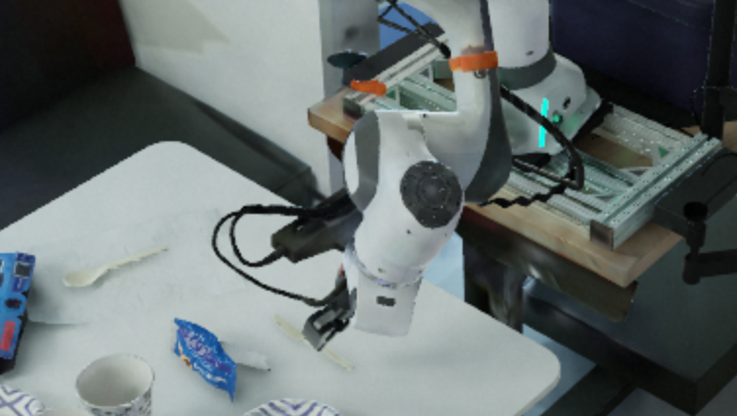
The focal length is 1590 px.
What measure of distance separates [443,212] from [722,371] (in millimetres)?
1365

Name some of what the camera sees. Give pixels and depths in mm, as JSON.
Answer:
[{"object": "paper cup", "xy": [104, 393], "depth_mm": 1858}, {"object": "white paper napkin", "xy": [128, 289], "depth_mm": 2106}]

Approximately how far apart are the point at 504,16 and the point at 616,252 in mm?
353

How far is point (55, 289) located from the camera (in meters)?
2.112

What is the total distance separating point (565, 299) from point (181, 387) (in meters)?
1.171

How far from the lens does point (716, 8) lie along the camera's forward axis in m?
2.169

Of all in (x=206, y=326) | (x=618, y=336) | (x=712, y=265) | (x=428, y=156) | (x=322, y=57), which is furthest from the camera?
(x=618, y=336)

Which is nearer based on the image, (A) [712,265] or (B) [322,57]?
(A) [712,265]

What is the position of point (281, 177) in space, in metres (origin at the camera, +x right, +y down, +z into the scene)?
(-0.149, -0.052, 2.737)

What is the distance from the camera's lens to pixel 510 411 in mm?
1895

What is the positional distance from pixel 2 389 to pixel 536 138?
0.808 metres

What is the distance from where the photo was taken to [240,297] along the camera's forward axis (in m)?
2.085

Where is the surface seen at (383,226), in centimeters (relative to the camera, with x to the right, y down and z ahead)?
(1.5, 1.9, 165.1)

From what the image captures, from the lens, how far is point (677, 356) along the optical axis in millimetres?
2823

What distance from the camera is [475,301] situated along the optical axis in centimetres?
248.4

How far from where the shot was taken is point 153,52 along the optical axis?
116.55 inches

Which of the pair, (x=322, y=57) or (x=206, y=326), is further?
(x=322, y=57)

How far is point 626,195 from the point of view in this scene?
218.4 cm
